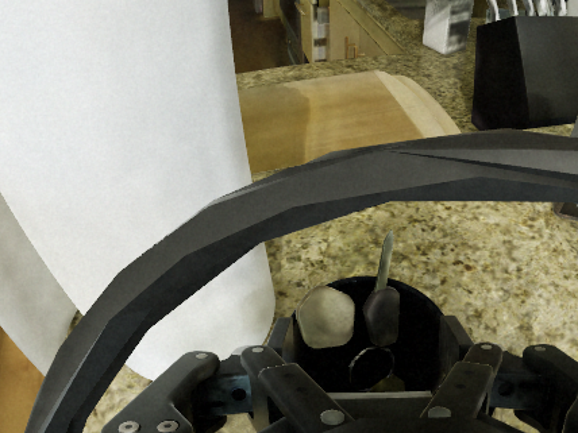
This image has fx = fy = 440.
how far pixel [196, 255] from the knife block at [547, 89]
roughly 63.2 cm
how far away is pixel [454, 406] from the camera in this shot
roughly 9.5 cm
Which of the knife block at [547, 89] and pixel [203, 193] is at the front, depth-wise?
pixel [203, 193]
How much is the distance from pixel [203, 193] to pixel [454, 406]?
roughly 13.9 cm
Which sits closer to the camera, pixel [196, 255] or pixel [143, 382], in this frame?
pixel [196, 255]
